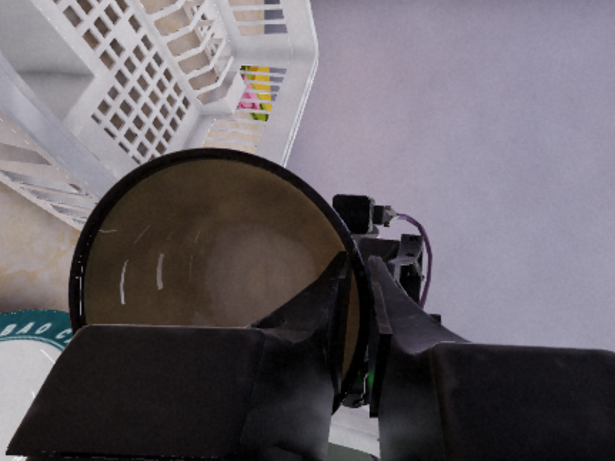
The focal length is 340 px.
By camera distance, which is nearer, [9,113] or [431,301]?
[9,113]

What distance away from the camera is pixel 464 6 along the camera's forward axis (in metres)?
0.637

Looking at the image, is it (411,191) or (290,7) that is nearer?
(290,7)

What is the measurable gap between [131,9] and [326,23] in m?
0.453

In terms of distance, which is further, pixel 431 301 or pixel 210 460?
pixel 431 301

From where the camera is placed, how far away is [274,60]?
563 mm

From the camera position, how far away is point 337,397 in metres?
0.124

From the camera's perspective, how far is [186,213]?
0.592ft

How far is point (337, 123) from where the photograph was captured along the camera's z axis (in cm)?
76.6

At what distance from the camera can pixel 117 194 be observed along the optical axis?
14.9 cm

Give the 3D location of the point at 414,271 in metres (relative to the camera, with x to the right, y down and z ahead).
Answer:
(0.094, 0.036, 0.274)

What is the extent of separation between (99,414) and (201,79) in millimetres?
574

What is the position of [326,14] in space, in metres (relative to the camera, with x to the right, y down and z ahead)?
(0.051, -0.450, 0.731)

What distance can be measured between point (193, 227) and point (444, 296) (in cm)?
69.2

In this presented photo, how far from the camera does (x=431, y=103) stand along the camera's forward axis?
2.251ft

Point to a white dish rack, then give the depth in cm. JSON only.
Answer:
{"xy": [4, 24], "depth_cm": 23.8}

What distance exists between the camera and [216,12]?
534 mm

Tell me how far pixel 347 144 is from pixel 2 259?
0.604 metres
